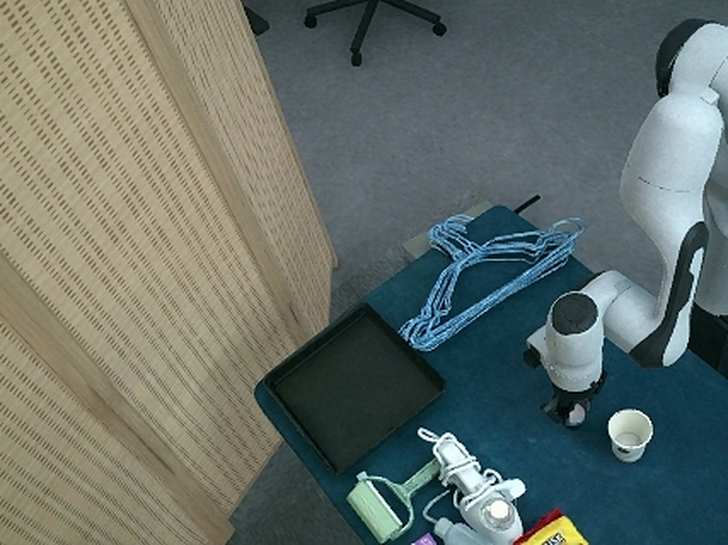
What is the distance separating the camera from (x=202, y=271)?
1.89 metres

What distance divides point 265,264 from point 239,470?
0.63 meters

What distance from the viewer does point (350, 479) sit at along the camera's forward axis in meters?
1.62

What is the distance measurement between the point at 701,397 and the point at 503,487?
425mm

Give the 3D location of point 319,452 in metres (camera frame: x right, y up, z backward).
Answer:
(-0.087, -0.351, -1.647)

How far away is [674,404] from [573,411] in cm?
19.3

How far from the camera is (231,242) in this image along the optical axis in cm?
194.7

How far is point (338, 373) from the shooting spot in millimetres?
1751

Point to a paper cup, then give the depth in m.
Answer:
(633, 424), 1.529 m

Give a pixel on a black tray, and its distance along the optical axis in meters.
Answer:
[370, 378], 1.728 meters

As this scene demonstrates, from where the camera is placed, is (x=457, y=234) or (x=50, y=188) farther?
(x=457, y=234)

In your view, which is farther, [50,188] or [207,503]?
[207,503]

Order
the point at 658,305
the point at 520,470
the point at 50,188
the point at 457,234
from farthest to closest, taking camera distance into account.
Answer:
the point at 457,234
the point at 520,470
the point at 50,188
the point at 658,305

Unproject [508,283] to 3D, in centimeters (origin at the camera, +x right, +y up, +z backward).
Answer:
(30.4, -2.3, -177.9)

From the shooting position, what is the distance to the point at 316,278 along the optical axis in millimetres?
2601

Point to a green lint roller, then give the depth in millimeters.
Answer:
(382, 515), 1497 millimeters

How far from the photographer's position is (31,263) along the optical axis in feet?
4.84

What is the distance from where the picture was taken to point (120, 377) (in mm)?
1780

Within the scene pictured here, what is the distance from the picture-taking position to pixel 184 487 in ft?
7.00

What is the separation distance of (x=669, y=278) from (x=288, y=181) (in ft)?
4.46

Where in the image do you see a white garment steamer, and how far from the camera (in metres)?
(510, 491), 1.472 metres
